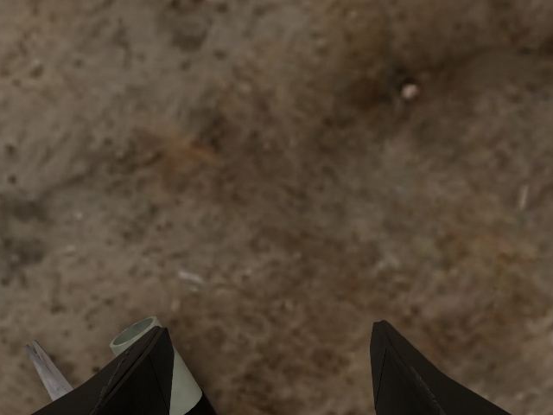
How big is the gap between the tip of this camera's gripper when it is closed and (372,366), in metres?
0.026

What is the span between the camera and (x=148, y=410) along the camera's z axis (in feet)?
0.419

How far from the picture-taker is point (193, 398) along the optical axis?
9.03 inches

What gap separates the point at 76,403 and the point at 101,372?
0.046ft

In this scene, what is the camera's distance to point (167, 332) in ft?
0.482

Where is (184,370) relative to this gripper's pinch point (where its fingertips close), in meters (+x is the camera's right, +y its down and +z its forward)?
(-0.029, 0.032, 0.086)

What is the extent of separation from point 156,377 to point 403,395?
4.9 cm

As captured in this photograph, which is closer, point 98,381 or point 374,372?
point 98,381

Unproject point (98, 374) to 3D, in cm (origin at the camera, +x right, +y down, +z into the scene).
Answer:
(-3.0, 2.8, 11.4)

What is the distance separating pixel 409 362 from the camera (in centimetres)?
11.6

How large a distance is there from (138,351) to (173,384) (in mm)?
104

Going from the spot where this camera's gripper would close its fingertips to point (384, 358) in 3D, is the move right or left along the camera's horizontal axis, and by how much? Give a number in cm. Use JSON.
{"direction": "right", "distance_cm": 2.2}

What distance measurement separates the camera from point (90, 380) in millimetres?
111

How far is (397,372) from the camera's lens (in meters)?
0.117

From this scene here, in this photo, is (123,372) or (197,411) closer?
(123,372)

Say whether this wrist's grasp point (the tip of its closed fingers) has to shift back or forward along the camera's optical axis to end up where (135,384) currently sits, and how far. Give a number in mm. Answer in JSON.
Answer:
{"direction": "back", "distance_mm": 26}

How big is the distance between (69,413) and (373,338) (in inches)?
2.76

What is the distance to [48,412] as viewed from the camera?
0.098 meters

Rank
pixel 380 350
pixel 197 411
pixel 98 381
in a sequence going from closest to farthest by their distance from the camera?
1. pixel 98 381
2. pixel 380 350
3. pixel 197 411

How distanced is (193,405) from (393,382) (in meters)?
0.123

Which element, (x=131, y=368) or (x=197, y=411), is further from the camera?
(x=197, y=411)

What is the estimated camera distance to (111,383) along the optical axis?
0.109 meters

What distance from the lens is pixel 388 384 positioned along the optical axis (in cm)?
12.6

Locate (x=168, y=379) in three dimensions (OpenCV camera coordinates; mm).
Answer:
(-23, 37, 145)

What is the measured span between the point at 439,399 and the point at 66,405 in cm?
5.5

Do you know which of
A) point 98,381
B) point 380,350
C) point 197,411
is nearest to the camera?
point 98,381

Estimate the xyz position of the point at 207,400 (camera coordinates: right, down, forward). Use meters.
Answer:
(-0.024, 0.067, 0.235)
